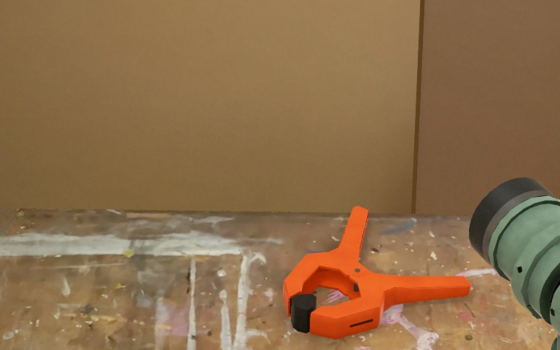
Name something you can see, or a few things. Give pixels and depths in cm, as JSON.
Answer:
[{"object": "orange spring clamp", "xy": [350, 278], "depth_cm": 138.8}]

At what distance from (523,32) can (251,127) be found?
433 millimetres

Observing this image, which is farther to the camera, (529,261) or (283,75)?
(283,75)

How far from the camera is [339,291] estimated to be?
1411mm

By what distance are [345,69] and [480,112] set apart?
8.20 inches

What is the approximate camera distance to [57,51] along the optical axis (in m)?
2.30

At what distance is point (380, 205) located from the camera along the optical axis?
2.44 m

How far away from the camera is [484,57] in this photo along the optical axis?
2.21m

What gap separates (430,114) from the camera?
2.26 metres

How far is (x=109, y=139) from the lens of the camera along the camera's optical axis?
2.38 meters

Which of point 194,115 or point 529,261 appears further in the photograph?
point 194,115

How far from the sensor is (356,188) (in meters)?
2.43

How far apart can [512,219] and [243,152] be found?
4.873ft

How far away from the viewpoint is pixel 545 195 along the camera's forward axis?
0.93m

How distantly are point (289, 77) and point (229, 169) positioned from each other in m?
0.18

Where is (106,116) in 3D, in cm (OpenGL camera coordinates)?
(-25.5, 8.6, -235.9)

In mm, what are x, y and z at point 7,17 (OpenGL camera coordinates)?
(-385, 222, -2275)

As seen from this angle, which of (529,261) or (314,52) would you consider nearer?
(529,261)
